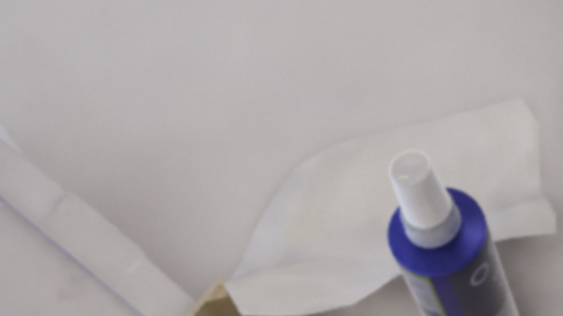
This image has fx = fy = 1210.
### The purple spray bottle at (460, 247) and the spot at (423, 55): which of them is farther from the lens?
The spot at (423, 55).

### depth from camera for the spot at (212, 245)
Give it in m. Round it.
0.81 m.

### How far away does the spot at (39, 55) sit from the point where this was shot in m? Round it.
0.97 m.

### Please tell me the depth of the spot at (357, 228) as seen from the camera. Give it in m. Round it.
0.78 m.

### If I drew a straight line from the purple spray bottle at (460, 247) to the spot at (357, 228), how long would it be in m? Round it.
0.20 m.

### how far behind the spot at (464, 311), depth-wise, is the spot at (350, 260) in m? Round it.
0.10 m.

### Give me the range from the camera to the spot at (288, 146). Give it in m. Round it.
0.84 m.

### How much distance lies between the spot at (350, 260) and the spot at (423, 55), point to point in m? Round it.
0.19 m.

